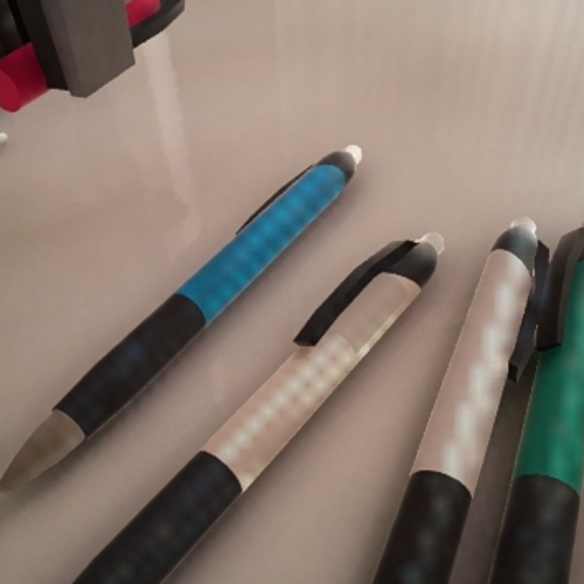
Q1. At what distance from the camera does the white pen located at (380,301) appear, in centimetres?
A1. 13.4 cm

Q2. Give the depth of the spot at (248,452) relative to the camera. Use centimetres.
A2. 10.6 cm

Q3. please estimate depth for the spot at (157,532)
Use centimetres.
A3. 9.4 cm

Q4. Say whether the spot at (398,307) sits closer to the lens than the spot at (254,438) does. Yes or no?
A4. no

Q5. Depth estimate for the blue pen located at (114,386), please. Use centimetres.
A5. 12.0 cm

